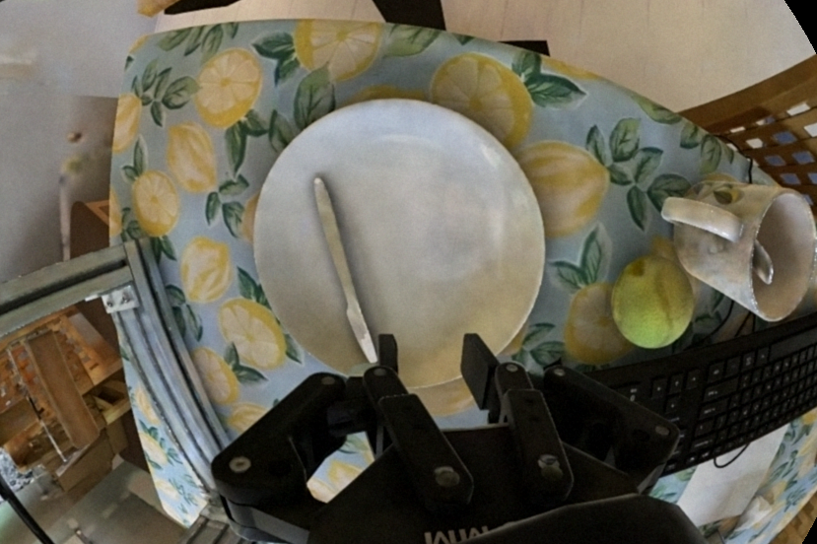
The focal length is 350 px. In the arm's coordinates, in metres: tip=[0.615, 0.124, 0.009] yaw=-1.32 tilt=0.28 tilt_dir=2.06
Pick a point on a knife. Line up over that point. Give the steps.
Knife: pixel (352, 308)
Where the gripper would land: (441, 288)
Offset right in the image ~ -0.067 m
Offset up in the image ~ -0.018 m
Image right, in the arm's axes = (cos(yaw), sin(yaw)) = (cos(-1.32), sin(-1.32)) = (0.248, -0.969)
Image up, in the arm's axes = (-sin(yaw), cos(yaw)) = (0.969, 0.248)
Move = offset right * image right + offset up * image up = -0.067 * (0.248, -0.969) + (-0.018) * (0.969, 0.248) = (-0.034, 0.060) m
Target = tip + move = (0.615, 0.124) + (-0.034, 0.060) = (0.581, 0.184) m
Distance to move = sqrt((-0.034)**2 + 0.060**2) = 0.069 m
Lined up before moving (within 0.02 m)? 0.069 >= 0.02, so no
